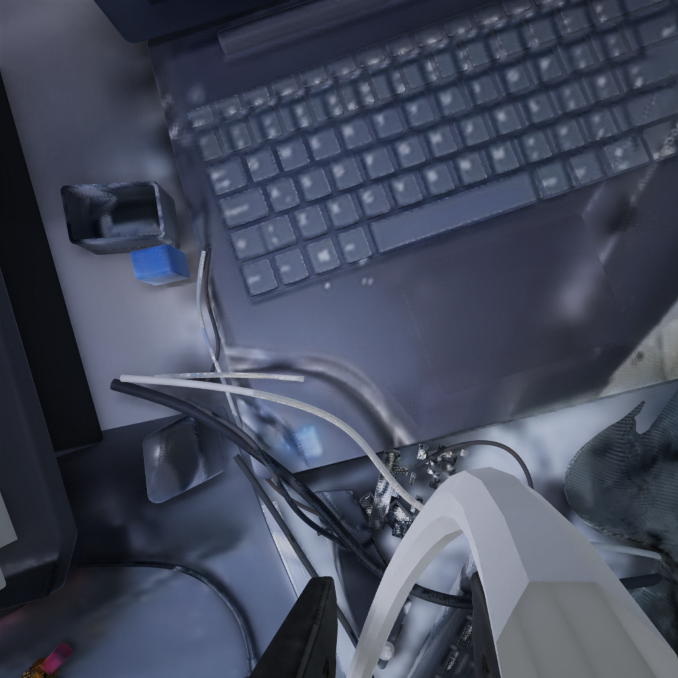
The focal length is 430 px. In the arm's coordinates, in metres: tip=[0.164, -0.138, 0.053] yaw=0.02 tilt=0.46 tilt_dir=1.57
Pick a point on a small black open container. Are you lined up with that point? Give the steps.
Small black open container: pixel (94, 205)
Spot straight below the gripper: (394, 457)
Error right in the image: about -0.169 m
Error up in the image: about 0.147 m
Image right, in the arm's axes = (cos(yaw), sin(yaw)) = (cos(0.02), sin(0.02)) = (1.000, 0.020)
Image up, in the arm's axes = (-sin(yaw), cos(yaw)) = (-0.020, 1.000)
Move = error right * image right + error up * image up = -0.169 * (1.000, 0.020) + 0.147 * (-0.020, 1.000) = (-0.172, 0.144) m
Target = tip + move = (0.164, -0.138) + (-0.172, 0.144) = (-0.008, 0.006) m
Length of the move = sqrt((-0.172)^2 + 0.144^2) = 0.224 m
Lined up (within 0.02 m)? 0.224 >= 0.02, so no
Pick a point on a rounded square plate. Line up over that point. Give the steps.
Rounded square plate: pixel (178, 460)
Spot straight below the gripper: (394, 457)
Error right in the image: about -0.115 m
Error up in the image: about 0.004 m
Image right, in the arm's axes = (cos(yaw), sin(yaw)) = (cos(0.02), sin(0.02)) = (1.000, 0.020)
Image up, in the arm's axes = (-sin(yaw), cos(yaw)) = (-0.020, 1.000)
Move = error right * image right + error up * image up = -0.115 * (1.000, 0.020) + 0.004 * (-0.020, 1.000) = (-0.115, 0.002) m
Target = tip + move = (0.164, -0.138) + (-0.115, 0.002) = (0.049, -0.136) m
Length of the move = sqrt((-0.115)^2 + 0.002^2) = 0.115 m
Lined up before the move (within 0.02 m)? 0.115 >= 0.02, so no
